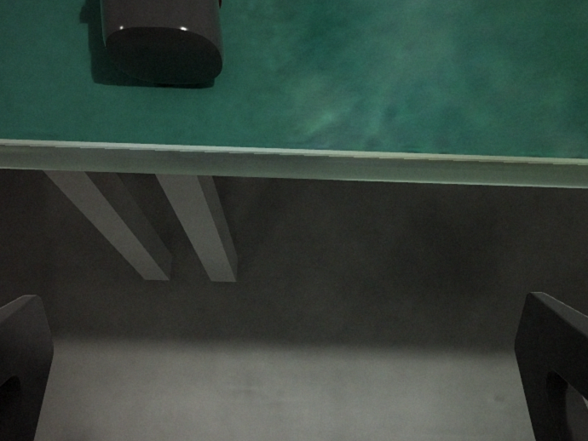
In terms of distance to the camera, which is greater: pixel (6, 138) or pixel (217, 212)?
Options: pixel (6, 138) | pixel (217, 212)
pixel (217, 212)
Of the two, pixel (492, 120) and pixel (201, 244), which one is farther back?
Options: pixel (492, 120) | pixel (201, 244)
pixel (201, 244)
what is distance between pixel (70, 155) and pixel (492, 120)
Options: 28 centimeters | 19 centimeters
19 centimeters
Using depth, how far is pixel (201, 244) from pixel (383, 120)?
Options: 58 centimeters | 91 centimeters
58 centimeters
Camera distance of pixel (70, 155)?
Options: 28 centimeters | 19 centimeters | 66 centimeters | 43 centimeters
28 centimeters
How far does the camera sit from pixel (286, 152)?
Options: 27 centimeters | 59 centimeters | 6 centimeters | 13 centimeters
27 centimeters
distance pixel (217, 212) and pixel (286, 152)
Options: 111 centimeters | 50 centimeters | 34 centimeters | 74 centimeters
50 centimeters
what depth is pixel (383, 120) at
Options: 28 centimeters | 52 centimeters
28 centimeters
